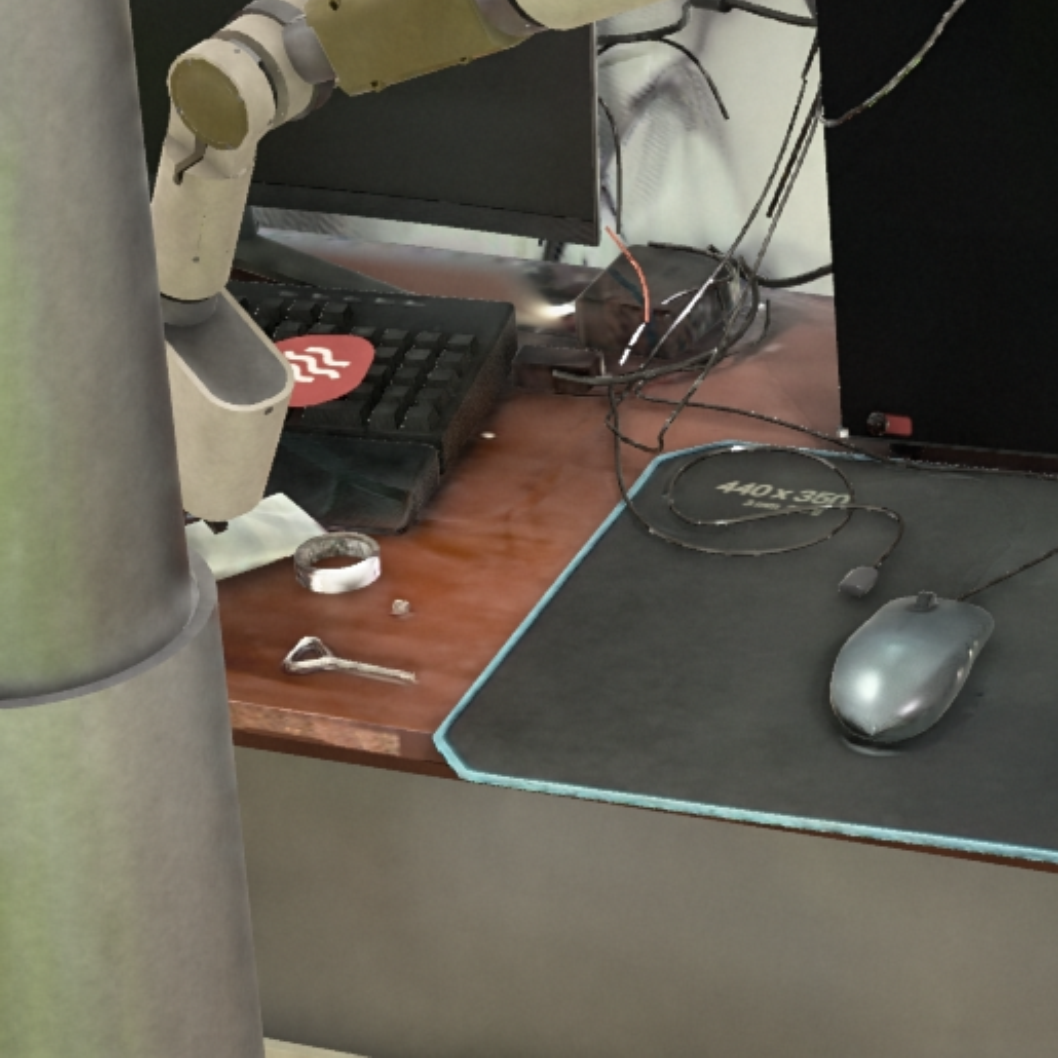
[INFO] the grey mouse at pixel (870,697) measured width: 0.06 meters
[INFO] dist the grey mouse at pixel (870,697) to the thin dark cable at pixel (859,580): 0.14 meters
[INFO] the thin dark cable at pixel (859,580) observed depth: 1.98 meters
